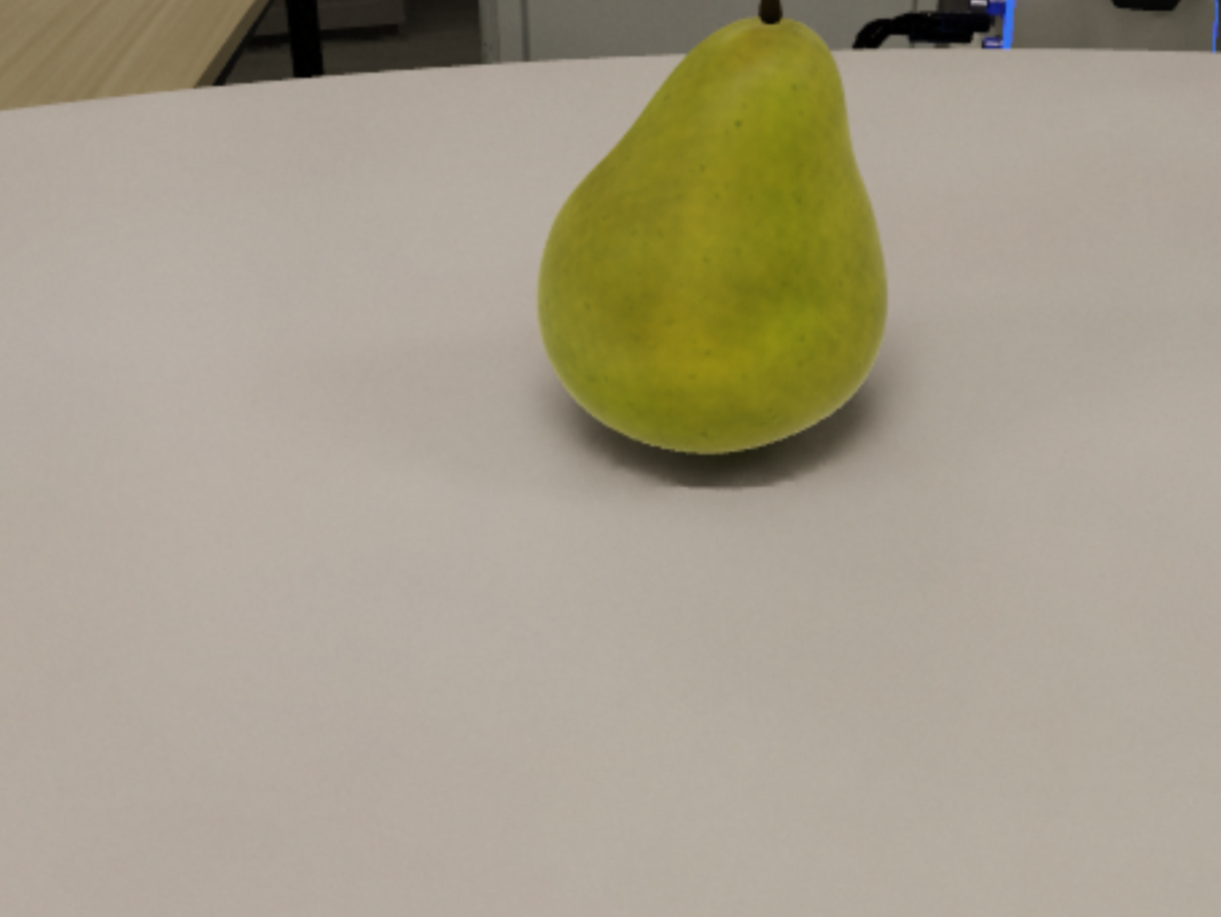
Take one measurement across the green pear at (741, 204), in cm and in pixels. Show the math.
Actual size ~ 6.8 cm
Endpoints: (543, 254), (860, 175)
Apparent size = sqrt((860 - 543)**2 + (254 - 175)**2) = 327 px
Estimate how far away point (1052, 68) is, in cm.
52.1
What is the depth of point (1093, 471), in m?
0.273
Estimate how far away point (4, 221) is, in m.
0.409
